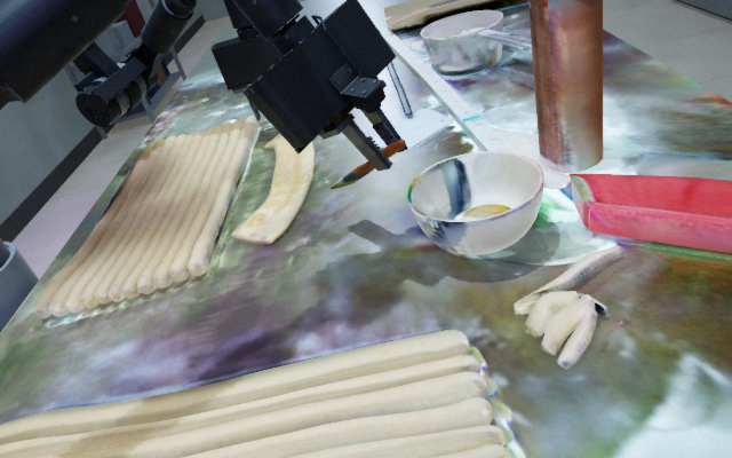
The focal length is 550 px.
[request] From the camera's point of view, is pixel 300,435 or the brown wooden rolling pin located at 573,89 farther away?
[reply] The brown wooden rolling pin located at 573,89, it's more distant.
[request] From the camera's point of view, is the pastry brush located at 356,172 or the cream rounded rod located at 450,366 farther away?
[reply] The pastry brush, it's more distant.
[request] From the camera's point of view, is the long red strip located at 683,216 or pixel 30,49 farther away?
[reply] The long red strip located at 683,216, it's more distant.
